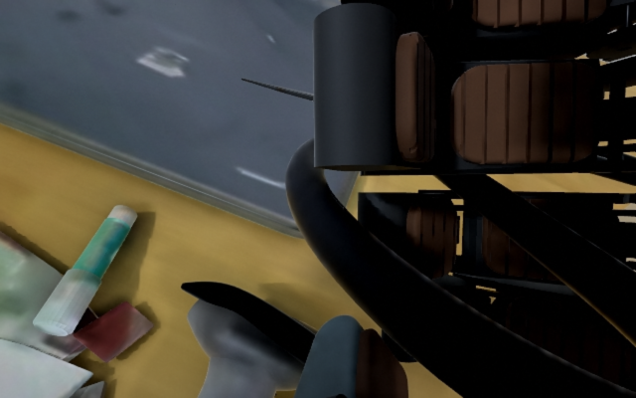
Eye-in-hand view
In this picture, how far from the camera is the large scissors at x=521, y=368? 2.7 cm
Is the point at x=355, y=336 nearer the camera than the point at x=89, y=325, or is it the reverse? the point at x=355, y=336
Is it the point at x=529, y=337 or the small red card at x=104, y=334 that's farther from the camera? the small red card at x=104, y=334
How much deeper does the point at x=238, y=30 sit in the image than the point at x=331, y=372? 38.1 cm
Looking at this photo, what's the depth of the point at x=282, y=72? 41.1 cm
